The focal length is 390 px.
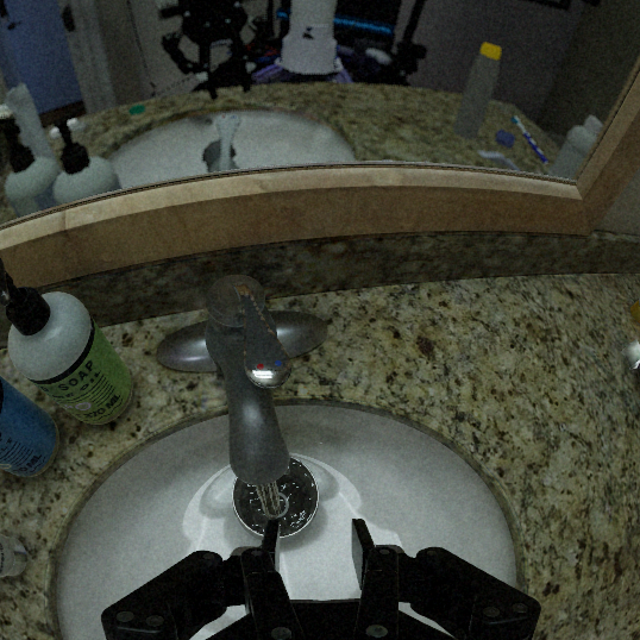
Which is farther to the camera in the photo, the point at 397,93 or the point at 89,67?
the point at 397,93

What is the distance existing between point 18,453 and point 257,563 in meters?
0.233

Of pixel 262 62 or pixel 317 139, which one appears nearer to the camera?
pixel 262 62

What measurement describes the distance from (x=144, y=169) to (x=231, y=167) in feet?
0.207

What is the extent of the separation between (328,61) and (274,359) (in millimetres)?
192

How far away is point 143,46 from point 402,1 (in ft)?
0.509

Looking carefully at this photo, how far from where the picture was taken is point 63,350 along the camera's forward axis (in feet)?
0.688

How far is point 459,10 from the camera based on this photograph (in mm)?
187

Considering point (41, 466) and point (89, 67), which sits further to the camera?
point (41, 466)

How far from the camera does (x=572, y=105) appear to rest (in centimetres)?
25.5

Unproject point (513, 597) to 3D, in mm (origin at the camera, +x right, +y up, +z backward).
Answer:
(63, -85, -89)

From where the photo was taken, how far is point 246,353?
21.4cm

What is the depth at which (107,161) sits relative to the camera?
0.750ft

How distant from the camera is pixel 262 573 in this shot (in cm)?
10.8

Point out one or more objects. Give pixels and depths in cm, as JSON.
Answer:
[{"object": "tap handle", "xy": [264, 361], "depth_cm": 21.2}, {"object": "green soap pump bottle", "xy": [58, 369], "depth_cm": 21.1}]

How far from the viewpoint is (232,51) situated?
193 mm

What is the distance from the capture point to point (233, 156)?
10.18 inches

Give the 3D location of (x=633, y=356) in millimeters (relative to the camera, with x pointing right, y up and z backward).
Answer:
(398, -30, -379)
